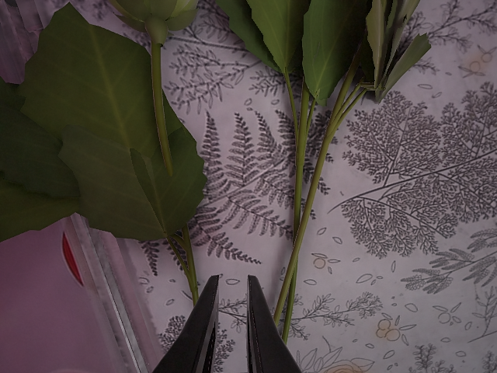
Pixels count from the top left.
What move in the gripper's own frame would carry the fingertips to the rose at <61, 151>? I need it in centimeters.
left by 8.9 centimeters, up by 5.7 centimeters and forward by 4.0 centimeters
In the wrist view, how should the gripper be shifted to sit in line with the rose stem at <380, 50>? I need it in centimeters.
right by 7.6 centimeters and up by 10.3 centimeters
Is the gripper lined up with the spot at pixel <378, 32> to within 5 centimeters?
no
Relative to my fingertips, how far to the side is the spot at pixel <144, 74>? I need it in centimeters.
left by 5.3 centimeters
